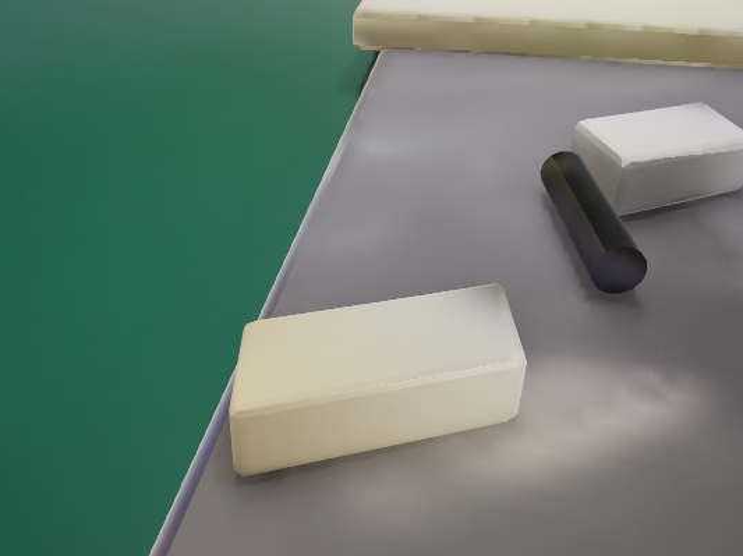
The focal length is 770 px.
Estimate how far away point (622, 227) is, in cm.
18.4
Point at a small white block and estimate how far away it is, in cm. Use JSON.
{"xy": [685, 169], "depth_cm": 21.7}
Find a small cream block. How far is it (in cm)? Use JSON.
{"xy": [400, 376], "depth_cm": 13.2}
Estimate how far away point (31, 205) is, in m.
0.261
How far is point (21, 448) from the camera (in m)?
0.169
